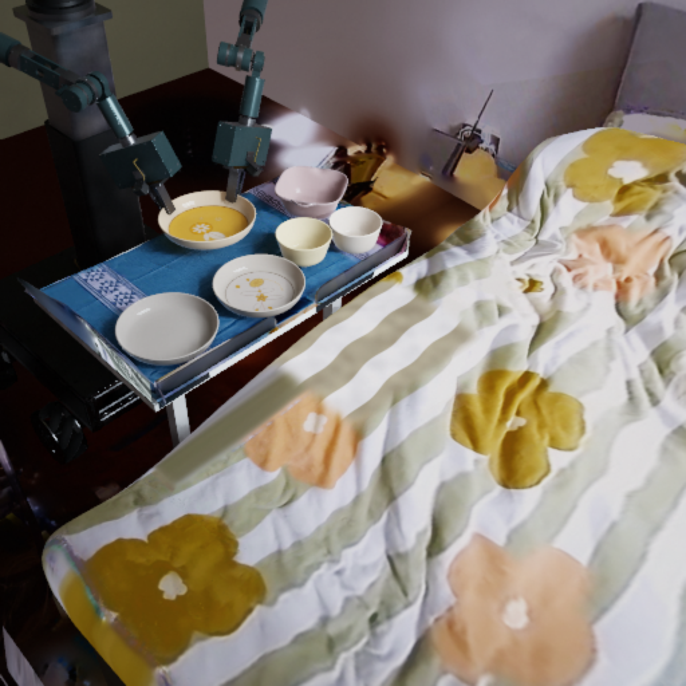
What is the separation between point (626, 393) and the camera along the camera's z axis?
1632mm

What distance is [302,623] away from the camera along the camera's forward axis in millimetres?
1229

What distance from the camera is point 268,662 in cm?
116.8

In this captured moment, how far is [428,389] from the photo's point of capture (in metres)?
1.600

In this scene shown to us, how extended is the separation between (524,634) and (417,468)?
1.157 ft

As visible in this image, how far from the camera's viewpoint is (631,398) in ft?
5.326

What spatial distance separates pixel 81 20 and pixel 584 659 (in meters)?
1.491

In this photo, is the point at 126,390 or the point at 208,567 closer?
the point at 208,567

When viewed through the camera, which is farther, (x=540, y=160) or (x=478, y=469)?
(x=540, y=160)

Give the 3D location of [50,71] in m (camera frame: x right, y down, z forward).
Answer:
(-0.557, -0.517, 1.483)

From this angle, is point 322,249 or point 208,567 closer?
point 208,567

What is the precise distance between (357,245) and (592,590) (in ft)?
2.627

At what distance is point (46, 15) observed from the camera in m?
1.557

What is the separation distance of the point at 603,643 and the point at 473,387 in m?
0.585

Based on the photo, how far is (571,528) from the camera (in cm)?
136.6

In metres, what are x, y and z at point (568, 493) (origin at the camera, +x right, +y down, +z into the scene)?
(0.412, 0.275, 1.421)

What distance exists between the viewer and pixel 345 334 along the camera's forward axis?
170.6cm

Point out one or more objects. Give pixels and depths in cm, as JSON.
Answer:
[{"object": "white bowl", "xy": [357, 233], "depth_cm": 171.1}, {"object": "cream yellow bowl", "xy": [296, 240], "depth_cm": 166.1}, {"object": "yellow plate", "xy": [204, 221], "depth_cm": 168.3}, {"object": "pink square basin", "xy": [308, 188], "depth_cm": 182.0}, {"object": "plain light grey plate", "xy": [184, 338], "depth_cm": 144.6}]
